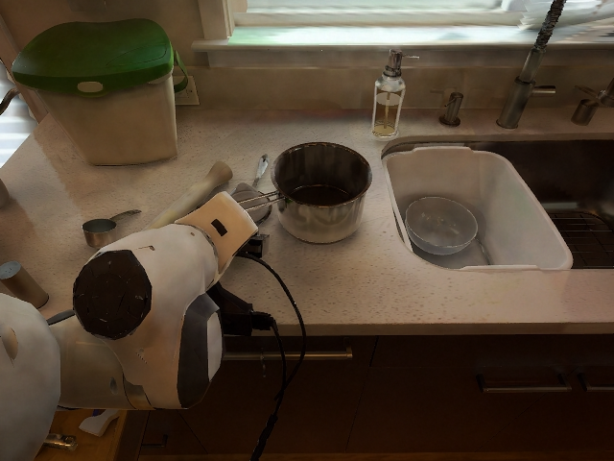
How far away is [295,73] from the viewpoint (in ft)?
3.050

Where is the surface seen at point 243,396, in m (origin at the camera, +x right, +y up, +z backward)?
(-0.137, -0.356, -0.827)

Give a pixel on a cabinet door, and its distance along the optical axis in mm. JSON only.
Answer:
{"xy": [415, 395], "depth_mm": 834}

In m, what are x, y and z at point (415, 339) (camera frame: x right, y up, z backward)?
(0.183, -0.183, -0.644)

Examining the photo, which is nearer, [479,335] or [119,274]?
[119,274]

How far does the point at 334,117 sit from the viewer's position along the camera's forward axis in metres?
0.970

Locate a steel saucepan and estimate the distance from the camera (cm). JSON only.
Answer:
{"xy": [302, 174], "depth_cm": 75.0}

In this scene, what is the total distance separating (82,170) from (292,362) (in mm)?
600

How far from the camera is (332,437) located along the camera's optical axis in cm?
105.7

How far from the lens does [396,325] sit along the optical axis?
1.891ft

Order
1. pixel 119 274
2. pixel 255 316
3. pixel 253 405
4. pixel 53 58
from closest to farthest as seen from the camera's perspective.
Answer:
pixel 119 274
pixel 255 316
pixel 53 58
pixel 253 405

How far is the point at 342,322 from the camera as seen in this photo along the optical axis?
22.65 inches

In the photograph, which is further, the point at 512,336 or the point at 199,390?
the point at 512,336

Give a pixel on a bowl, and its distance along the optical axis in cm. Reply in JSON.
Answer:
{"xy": [428, 230], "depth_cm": 99.4}

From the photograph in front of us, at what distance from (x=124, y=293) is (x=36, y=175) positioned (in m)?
0.688

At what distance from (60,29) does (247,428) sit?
0.994 meters

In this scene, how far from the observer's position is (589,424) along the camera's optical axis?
987 millimetres

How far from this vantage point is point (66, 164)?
839 millimetres

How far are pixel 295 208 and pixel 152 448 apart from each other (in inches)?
31.99

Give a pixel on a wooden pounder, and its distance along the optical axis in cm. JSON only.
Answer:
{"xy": [223, 172], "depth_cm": 76.3}

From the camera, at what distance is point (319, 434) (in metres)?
1.036
